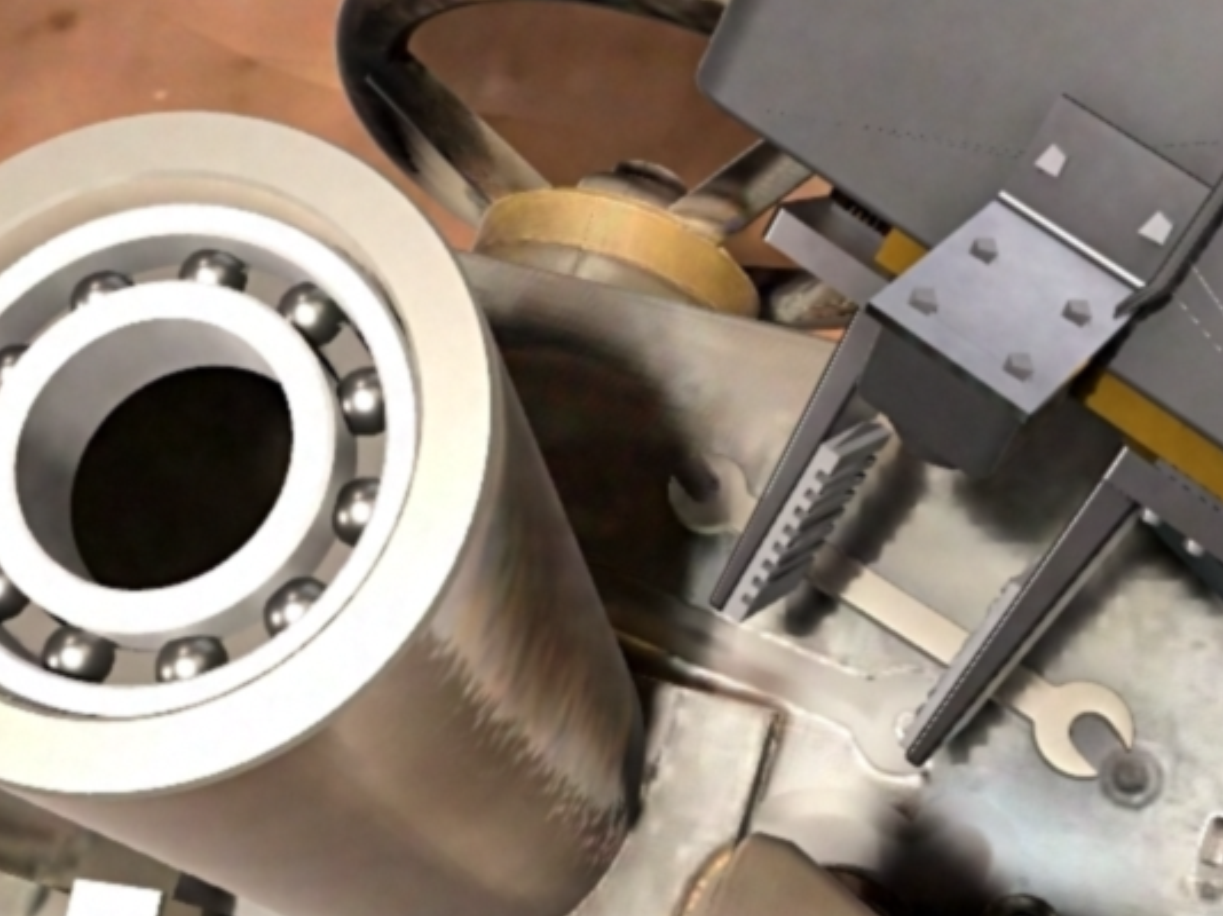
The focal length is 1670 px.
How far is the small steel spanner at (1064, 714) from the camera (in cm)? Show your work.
Real span ≈ 2.0 cm
Endpoints: (1033, 741), (1101, 683)
Apparent span = √((1101 − 1033)² + (741 − 683)²) = 89 px
Depth = focal length × real span ÷ apparent span = 1670 × 2.0 ÷ 89 = 37.5 cm
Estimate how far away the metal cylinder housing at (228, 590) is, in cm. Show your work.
Real span ≈ 9.0 cm
Endpoints: (115, 840), (408, 195)
Apparent span = √((408 − 115)² + (840 − 195)²) = 708 px
Depth = focal length × real span ÷ apparent span = 1670 × 9.0 ÷ 708 = 21.2 cm
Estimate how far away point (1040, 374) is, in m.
0.225
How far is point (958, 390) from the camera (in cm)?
22.8
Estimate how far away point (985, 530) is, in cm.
38.7
